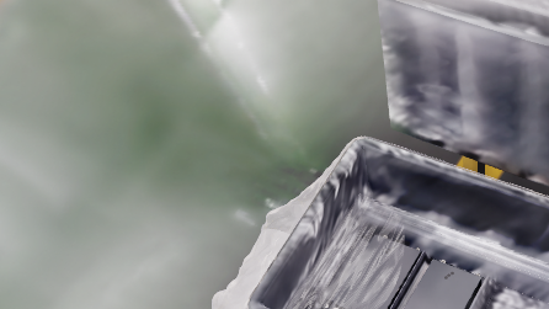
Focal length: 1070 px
**which is nearer, pixel column 341, row 63 or the dark packing crate @ column 376, row 164**
The dark packing crate @ column 376, row 164

**Ranking pixel column 124, row 44 and pixel column 473, row 182 by distance from the camera, which comes out farther?**
Pixel column 124, row 44

**Could you check which is nearer to the camera, pixel column 444, row 86 or pixel column 53, row 236?**
Pixel column 444, row 86

**The dark packing crate @ column 376, row 164 to pixel column 124, row 44, how far? Round it.**
About 1.4 m

**Can you tell how far pixel column 219, row 170 is from the camera? Round it.**
About 2.6 m

**How far off is pixel column 219, row 170 from pixel column 53, row 236? Round it.**
About 0.4 m

**How far does the camera sit from pixel column 377, row 172? Round it.**
About 1.7 m

